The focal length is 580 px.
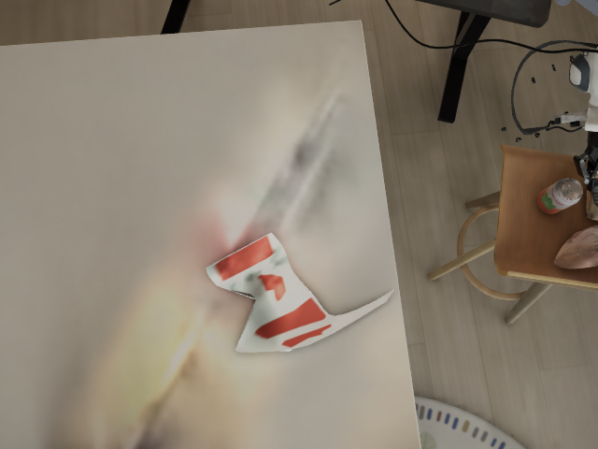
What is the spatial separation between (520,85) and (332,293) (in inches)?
60.68

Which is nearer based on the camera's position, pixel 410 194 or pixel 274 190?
pixel 274 190

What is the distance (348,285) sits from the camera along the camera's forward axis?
1110 mm

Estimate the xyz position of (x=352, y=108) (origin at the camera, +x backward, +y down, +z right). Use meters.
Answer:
(-1.206, -0.241, 0.111)

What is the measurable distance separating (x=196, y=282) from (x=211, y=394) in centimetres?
20.6

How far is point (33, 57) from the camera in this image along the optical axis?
1.220 metres

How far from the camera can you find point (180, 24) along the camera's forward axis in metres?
2.184

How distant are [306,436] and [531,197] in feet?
2.837

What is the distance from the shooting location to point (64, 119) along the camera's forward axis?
3.890 feet

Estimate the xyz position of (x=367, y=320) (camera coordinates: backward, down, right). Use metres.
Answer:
(-1.094, 0.180, 0.129)

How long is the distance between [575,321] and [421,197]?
2.211 ft

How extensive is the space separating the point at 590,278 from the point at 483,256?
63.1 cm

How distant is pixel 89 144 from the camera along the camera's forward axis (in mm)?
1173

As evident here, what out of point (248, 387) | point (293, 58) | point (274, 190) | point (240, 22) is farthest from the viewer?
point (240, 22)

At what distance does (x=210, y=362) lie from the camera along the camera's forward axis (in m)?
1.068

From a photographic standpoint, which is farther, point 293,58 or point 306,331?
point 293,58

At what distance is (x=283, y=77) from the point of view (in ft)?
4.005

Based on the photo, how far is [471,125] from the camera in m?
2.199

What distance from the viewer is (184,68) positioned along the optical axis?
1.221 m

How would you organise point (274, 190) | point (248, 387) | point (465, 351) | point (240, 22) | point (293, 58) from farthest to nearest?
point (240, 22) → point (465, 351) → point (293, 58) → point (274, 190) → point (248, 387)

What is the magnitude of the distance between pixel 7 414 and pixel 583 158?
1362mm

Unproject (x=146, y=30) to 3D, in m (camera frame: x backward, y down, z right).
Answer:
(-2.280, -0.759, -0.598)

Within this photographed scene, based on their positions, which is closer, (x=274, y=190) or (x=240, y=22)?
(x=274, y=190)
